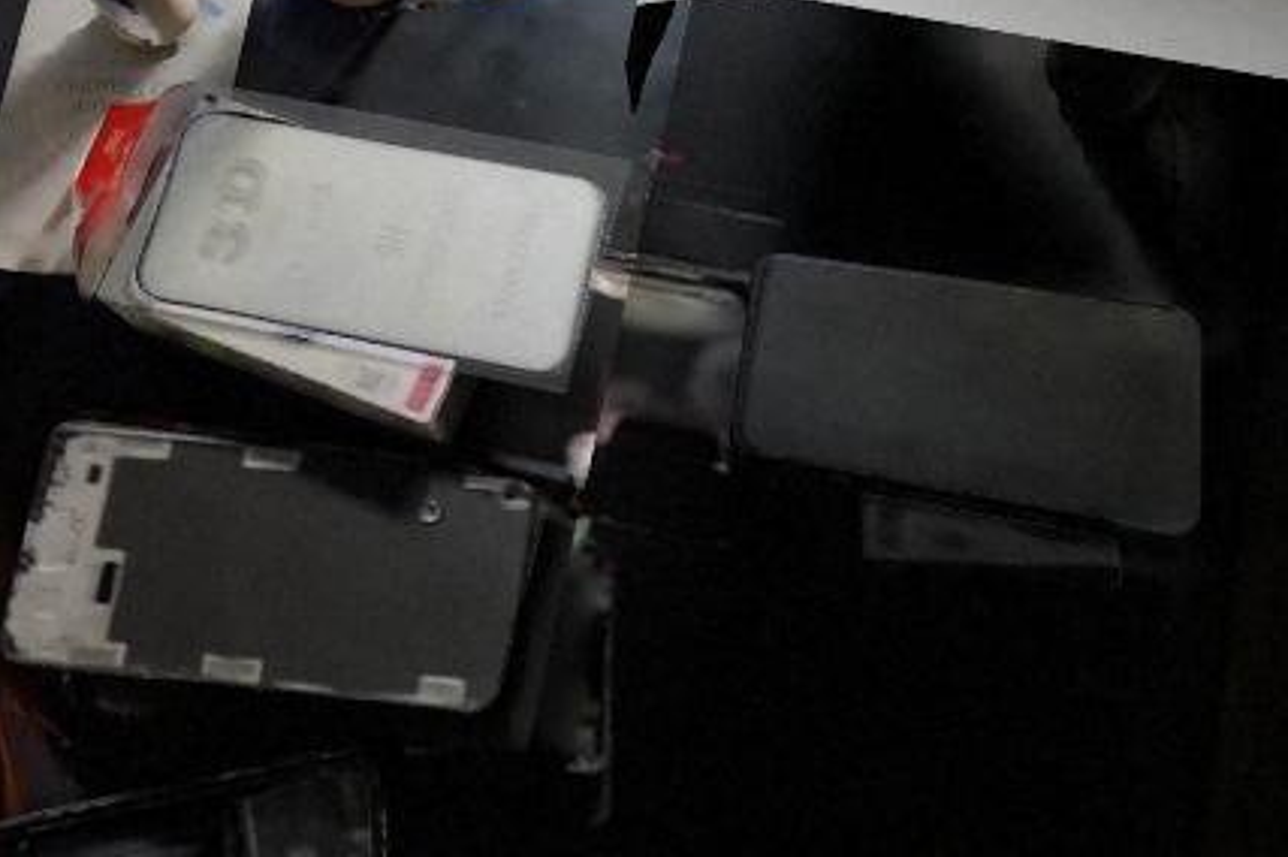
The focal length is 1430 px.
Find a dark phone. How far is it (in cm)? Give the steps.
Position in the image: (1105, 414)
Endpoints: (739, 363), (1199, 427)
Size in the image = sqrt((1199 - 739)^2 + (427 - 363)^2) = 464 px
True size ≈ 14.2 cm
Distance from the camera = focal length * true size / size in the image = 1430 * 14.2 / 464 = 43.8 cm
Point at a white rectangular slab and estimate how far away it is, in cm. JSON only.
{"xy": [505, 239], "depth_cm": 44.8}
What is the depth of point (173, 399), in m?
0.477
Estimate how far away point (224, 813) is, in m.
0.427
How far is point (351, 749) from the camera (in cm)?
42.7
